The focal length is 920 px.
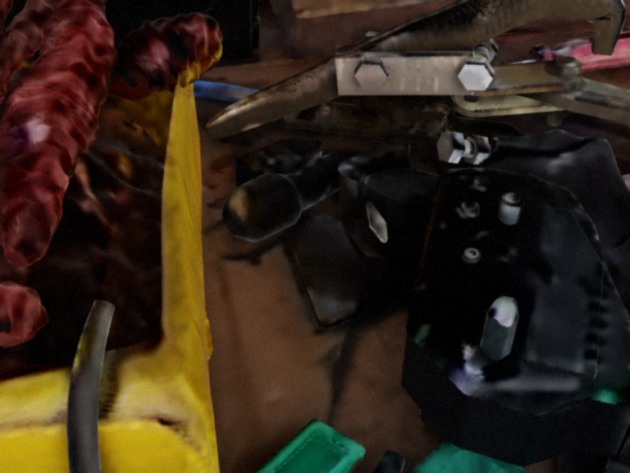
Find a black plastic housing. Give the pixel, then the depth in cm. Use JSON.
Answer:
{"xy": [543, 320], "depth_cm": 31.4}

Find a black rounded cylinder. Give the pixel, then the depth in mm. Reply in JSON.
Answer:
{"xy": [267, 195], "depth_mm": 413}

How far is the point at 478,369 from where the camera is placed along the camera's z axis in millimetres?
298

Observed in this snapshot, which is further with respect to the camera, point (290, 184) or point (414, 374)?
point (290, 184)

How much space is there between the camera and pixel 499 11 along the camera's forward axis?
413mm

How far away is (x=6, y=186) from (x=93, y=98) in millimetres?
48

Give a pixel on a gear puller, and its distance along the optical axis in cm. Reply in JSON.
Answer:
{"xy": [424, 62], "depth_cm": 42.5}

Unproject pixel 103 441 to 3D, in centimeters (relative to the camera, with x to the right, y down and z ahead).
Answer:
(-5.9, 5.7, 25.4)

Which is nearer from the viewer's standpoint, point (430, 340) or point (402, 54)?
point (430, 340)

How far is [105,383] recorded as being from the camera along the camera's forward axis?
25.1 cm

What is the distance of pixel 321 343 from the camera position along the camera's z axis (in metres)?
0.38

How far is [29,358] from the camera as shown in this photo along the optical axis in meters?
0.29

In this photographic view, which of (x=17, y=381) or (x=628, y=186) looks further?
(x=628, y=186)

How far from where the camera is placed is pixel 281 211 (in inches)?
16.35

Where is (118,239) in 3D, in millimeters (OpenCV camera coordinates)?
(-71, 1, 331)

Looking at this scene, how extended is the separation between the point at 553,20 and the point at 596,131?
0.358 feet

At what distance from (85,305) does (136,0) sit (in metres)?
0.26

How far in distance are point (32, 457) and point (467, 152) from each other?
0.828 ft

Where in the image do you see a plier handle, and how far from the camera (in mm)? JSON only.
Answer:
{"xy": [90, 360], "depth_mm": 248}

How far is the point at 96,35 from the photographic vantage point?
320 millimetres

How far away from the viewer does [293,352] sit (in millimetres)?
380
